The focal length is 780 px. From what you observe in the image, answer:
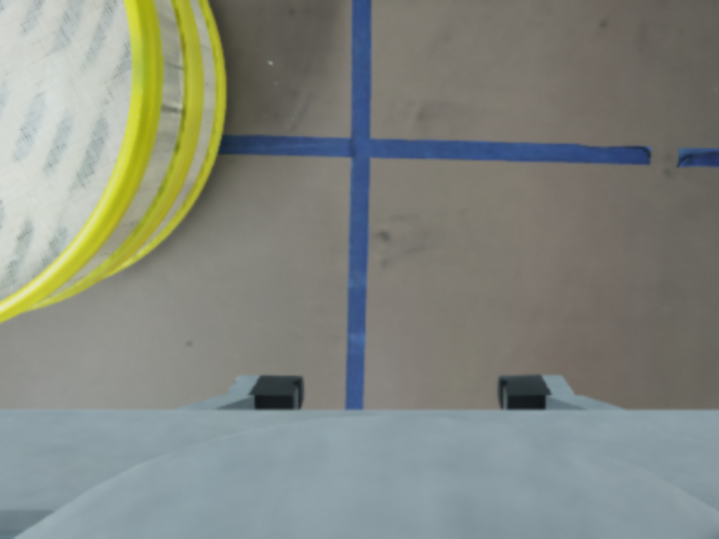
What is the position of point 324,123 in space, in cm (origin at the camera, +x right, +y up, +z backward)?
(-1.8, 7.7, -41.6)

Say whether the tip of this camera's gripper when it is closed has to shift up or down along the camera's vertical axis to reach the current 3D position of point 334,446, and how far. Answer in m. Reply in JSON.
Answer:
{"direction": "up", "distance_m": 0.021}

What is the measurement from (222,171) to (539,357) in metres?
0.201

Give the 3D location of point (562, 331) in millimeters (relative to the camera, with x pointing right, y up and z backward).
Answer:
(112, -34, -427)

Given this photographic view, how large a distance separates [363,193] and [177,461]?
37.1cm

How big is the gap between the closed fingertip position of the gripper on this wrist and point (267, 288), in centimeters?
25.5

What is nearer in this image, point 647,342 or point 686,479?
point 686,479

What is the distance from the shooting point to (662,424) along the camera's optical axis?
4.73 inches

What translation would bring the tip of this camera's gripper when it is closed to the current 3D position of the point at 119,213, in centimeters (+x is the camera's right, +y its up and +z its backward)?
(-10.2, 5.4, -12.3)

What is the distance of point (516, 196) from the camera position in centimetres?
41.6

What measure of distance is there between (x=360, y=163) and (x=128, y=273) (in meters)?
0.140

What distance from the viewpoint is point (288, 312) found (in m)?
0.434

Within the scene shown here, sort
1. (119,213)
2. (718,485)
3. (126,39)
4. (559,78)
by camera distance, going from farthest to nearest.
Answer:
(559,78), (126,39), (119,213), (718,485)

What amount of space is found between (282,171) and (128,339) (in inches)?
5.01

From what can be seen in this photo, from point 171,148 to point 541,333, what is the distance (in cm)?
21.8

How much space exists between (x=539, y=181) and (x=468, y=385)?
11.9 centimetres

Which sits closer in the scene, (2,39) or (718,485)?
(718,485)

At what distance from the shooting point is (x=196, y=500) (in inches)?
1.83

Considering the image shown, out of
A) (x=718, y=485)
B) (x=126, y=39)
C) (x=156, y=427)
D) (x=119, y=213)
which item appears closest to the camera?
(x=718, y=485)

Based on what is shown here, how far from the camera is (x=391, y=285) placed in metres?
0.428

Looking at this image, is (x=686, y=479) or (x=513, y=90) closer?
(x=686, y=479)

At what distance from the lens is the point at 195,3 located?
385 mm

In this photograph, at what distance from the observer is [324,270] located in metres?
0.429

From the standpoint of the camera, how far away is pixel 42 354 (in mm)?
446

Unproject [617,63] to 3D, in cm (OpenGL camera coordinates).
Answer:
(13.5, 10.8, -40.1)

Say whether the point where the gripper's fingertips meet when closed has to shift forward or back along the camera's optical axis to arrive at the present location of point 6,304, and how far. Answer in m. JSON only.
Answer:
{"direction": "forward", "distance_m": 0.124}

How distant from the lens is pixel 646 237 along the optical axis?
0.415 m
